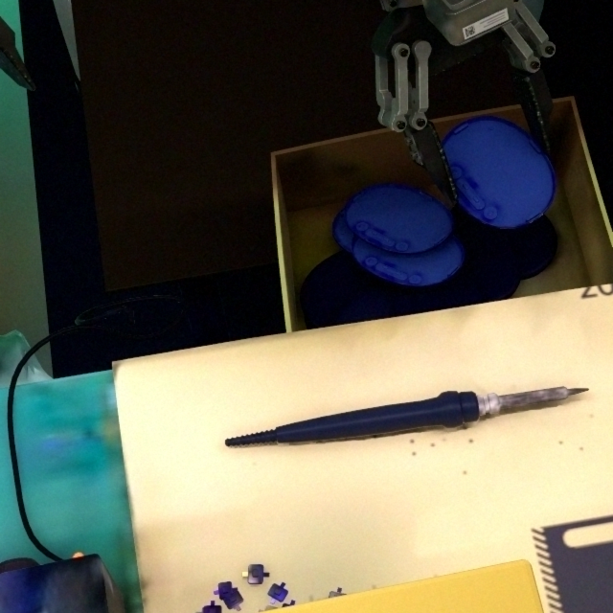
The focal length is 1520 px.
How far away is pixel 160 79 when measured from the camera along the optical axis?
4.545ft

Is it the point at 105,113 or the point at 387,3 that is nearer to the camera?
the point at 387,3

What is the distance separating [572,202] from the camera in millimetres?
1090

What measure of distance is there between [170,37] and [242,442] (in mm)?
605

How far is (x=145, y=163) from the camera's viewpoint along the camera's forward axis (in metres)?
1.35

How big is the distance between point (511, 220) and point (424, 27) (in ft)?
0.45

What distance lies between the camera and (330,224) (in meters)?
1.10

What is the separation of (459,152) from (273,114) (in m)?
0.42

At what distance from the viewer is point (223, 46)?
139.8 cm

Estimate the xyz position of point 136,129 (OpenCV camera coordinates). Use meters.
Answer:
(-0.153, -0.159, 1.362)

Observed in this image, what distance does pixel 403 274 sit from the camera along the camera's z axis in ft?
3.41

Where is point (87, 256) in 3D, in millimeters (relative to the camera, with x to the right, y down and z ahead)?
(-263, -60, 1822)

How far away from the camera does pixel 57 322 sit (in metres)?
1.78

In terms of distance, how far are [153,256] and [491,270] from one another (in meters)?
0.35

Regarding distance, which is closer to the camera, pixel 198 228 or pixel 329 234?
pixel 329 234

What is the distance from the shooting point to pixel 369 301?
41.19 inches

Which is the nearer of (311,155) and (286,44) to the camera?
(311,155)
